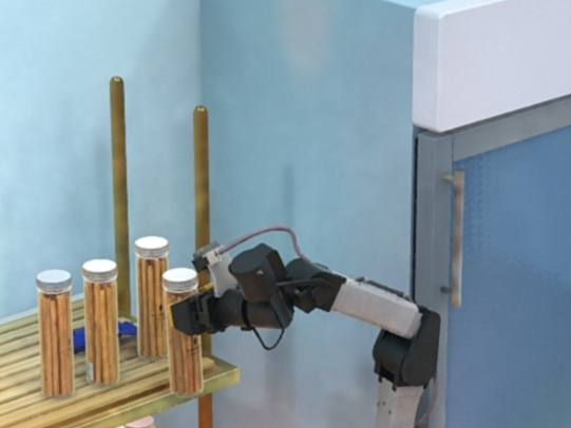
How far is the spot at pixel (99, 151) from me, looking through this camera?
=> 347 cm
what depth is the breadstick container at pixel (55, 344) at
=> 305 cm
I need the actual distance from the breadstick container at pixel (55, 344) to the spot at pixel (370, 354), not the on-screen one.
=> 62 cm
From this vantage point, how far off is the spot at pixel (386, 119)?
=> 322 cm
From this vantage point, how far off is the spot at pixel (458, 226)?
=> 319 cm
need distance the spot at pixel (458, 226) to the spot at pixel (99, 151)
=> 68 cm
